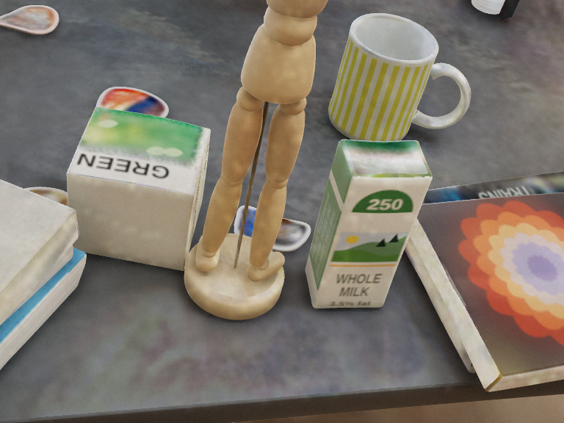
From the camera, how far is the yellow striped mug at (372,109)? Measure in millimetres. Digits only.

672

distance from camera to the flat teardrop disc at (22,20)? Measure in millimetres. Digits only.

742

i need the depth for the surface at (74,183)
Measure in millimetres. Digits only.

507

